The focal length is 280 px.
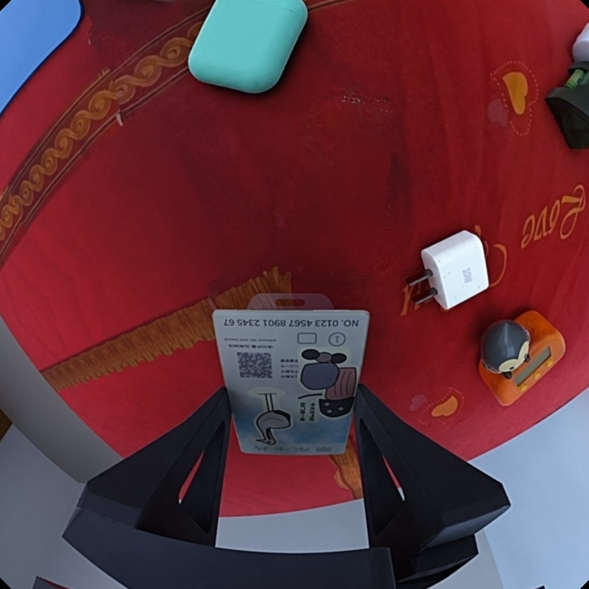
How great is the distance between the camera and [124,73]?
9.8 centimetres

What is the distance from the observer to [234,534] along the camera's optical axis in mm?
1301

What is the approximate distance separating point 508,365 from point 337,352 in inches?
4.45

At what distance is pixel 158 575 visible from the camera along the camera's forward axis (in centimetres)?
3.0

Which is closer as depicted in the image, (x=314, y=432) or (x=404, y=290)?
(x=314, y=432)

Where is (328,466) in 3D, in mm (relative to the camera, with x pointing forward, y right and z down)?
(243, 34, 171)

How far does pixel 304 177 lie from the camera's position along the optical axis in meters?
0.13

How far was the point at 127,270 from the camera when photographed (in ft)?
0.49

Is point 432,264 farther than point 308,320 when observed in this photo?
Yes

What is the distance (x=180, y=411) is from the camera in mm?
204

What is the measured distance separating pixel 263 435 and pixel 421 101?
0.19m

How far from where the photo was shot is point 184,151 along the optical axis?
121 mm

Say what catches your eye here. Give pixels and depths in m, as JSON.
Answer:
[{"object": "white plug charger", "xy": [451, 268], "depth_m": 0.129}, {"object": "orange timer", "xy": [506, 361], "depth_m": 0.128}, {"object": "mint green earbud case", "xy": [251, 57], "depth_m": 0.086}]

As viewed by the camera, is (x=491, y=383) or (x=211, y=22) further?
(x=491, y=383)

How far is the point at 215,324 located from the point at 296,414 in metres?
0.06

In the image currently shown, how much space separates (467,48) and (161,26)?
165 millimetres

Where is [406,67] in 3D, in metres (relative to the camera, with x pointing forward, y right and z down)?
(0.102, 0.056, -0.115)

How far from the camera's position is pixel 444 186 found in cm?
13.0
